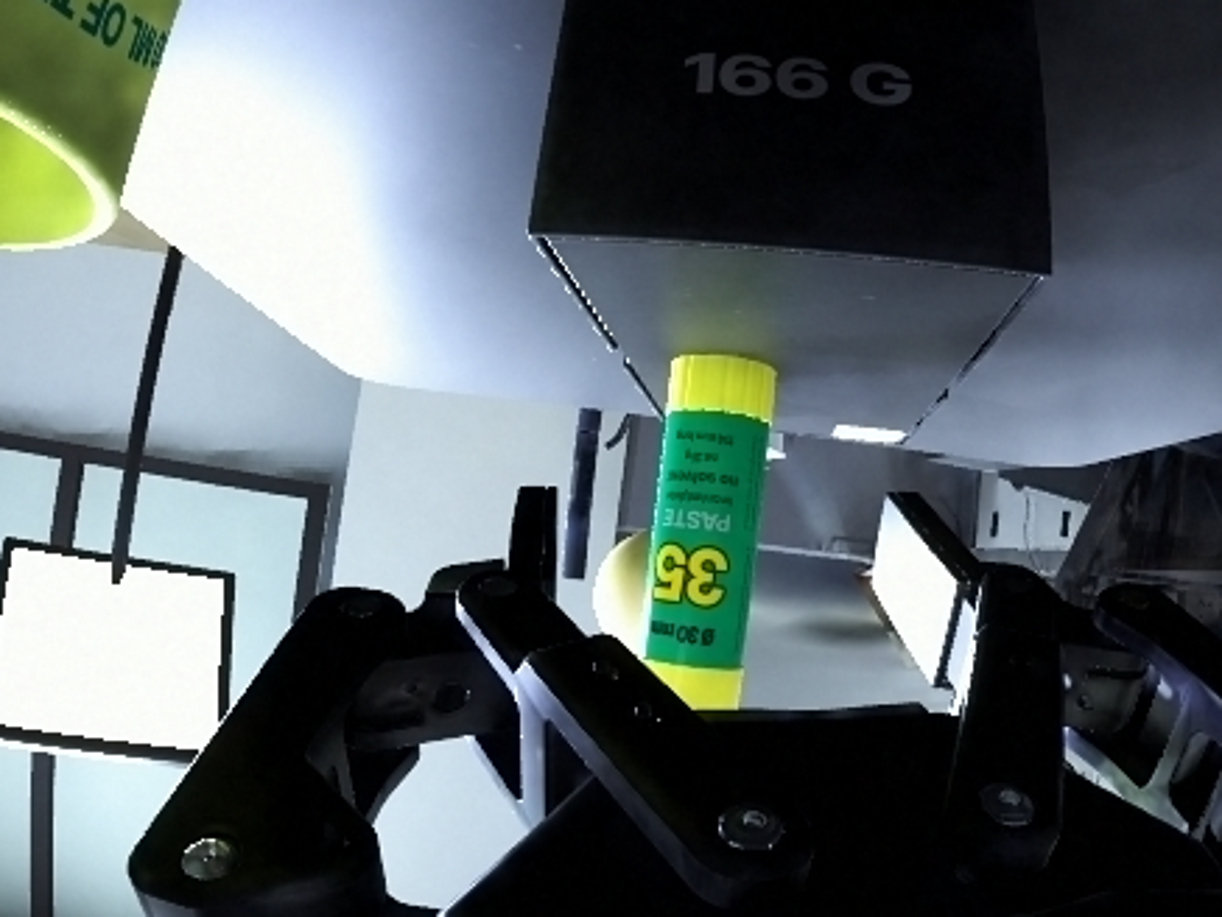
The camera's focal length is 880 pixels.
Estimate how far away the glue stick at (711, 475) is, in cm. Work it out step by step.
True size ≈ 8.4 cm
Opposite edges: (689, 665), (726, 355)
Apparent size = √((726 − 689)² + (665 − 355)²) = 312 px
Distance = focal length × true size / apparent size = 880 × 8.4 / 312 = 23.7 cm
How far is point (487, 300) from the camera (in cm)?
48.9
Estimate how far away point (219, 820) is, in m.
0.076
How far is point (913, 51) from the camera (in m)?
0.155
